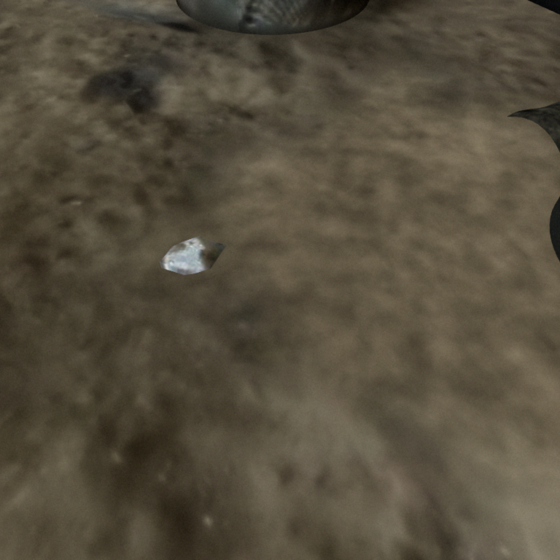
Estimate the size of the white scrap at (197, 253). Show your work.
Actual size ≈ 4.3 cm
Endpoints: (160, 264), (224, 247)
Size in pixels = √((224 − 160)² + (264 − 247)²) = 66 px
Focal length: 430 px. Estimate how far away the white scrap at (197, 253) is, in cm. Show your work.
Depth = focal length × actual size ÷ size in pixels = 430 × 4.3 ÷ 66 = 28.0 cm
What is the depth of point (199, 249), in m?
0.280
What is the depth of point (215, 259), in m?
0.281
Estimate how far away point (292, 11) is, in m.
0.452
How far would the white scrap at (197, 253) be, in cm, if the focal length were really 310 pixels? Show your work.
Depth = focal length × actual size ÷ size in pixels = 310 × 4.3 ÷ 66 = 20.2 cm
